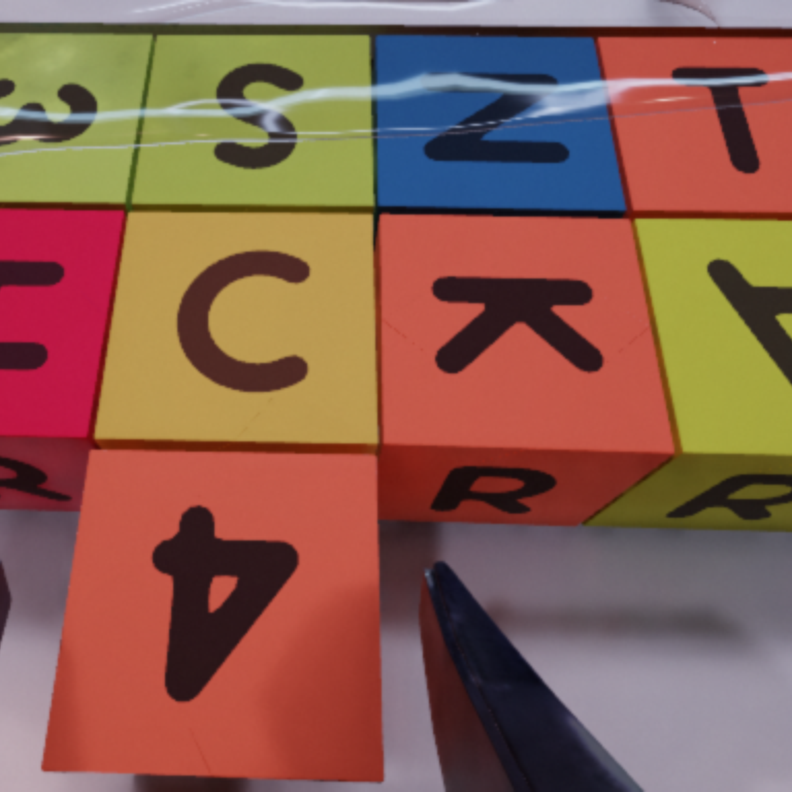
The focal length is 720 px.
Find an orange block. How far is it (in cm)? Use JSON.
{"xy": [180, 574], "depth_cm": 11.4}
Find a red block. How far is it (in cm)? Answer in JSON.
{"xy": [11, 419], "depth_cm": 12.6}
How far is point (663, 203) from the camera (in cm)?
14.2
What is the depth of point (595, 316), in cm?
13.2
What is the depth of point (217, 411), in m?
0.126
